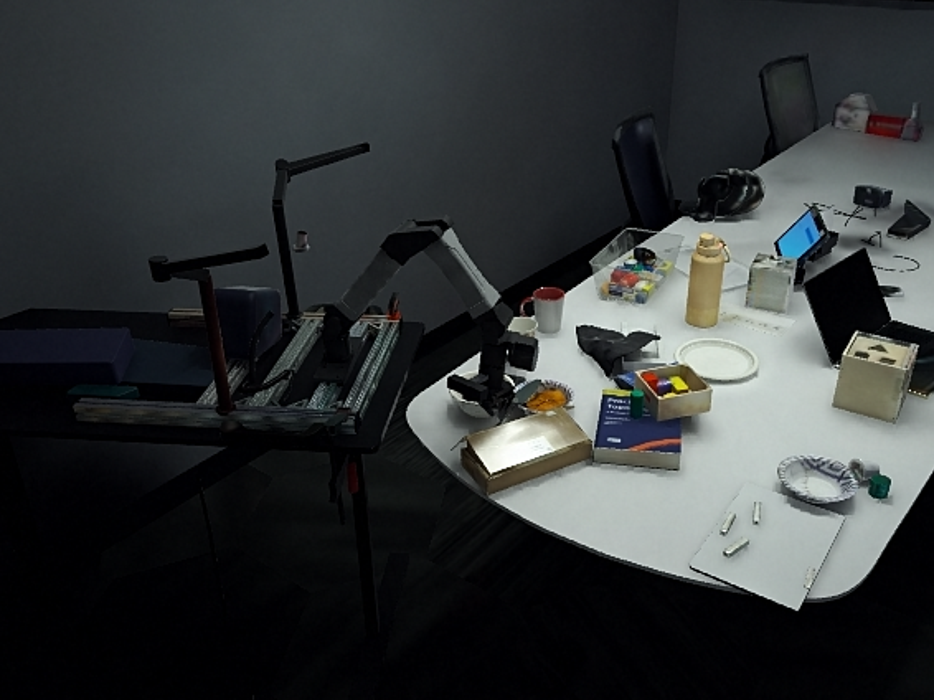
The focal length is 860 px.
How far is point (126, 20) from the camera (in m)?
2.348
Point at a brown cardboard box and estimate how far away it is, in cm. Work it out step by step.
Position in the image: (500, 464)
Edge pixels: (465, 469), (580, 427)
Size in the image = √((580 - 465)² + (469 - 427)²) = 122 px
Real size ≈ 26.7 cm
Depth = focal length × real size / size in the image = 860 × 26.7 / 122 = 188.2 cm
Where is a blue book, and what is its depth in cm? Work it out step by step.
Position in the image: (659, 438)
Edge pixels: (597, 425), (681, 433)
Size in the image = √((681 - 597)² + (433 - 425)²) = 84 px
Real size ≈ 18.4 cm
Depth = focal length × real size / size in the image = 860 × 18.4 / 84 = 188.4 cm
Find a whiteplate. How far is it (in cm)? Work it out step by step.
Position in the image: (723, 360)
Edge pixels: (674, 359), (759, 359)
Size in the image = 759 - 674 = 85 px
Real size ≈ 21.5 cm
Depth = focal length × real size / size in the image = 860 × 21.5 / 85 = 217.5 cm
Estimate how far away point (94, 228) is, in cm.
244.6
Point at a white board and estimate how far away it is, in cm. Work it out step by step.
Position in the image: (784, 529)
Edge pixels: (717, 522), (821, 565)
Size in the image = √((821 - 717)² + (565 - 522)²) = 113 px
Real size ≈ 20.0 cm
Depth = focal length × real size / size in the image = 860 × 20.0 / 113 = 152.2 cm
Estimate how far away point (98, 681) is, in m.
2.313
